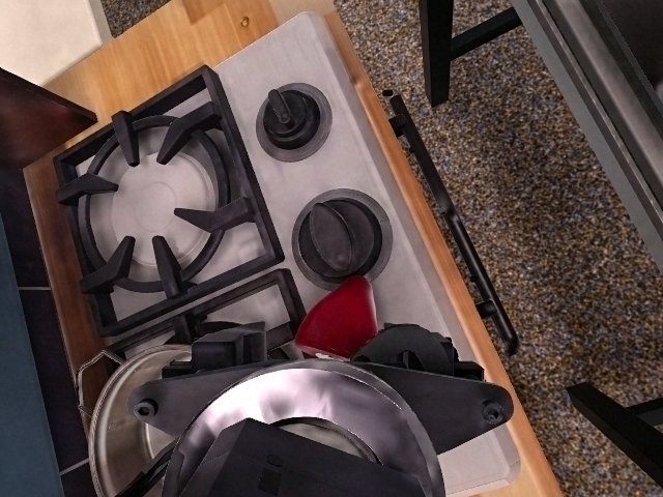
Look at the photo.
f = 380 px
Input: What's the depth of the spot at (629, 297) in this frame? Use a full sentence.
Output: The spot at (629, 297) appears at a camera distance of 63.7 cm.
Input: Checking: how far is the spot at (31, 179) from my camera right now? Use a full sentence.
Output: Seen from the camera, the spot at (31, 179) lies at a depth of 30.5 cm.
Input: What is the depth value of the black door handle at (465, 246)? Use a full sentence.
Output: In this image, the depth of the black door handle at (465, 246) is roughly 26.1 cm.
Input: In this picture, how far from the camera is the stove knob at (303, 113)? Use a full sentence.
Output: From the viewpoint of this photo, the stove knob at (303, 113) is 21.5 cm away.
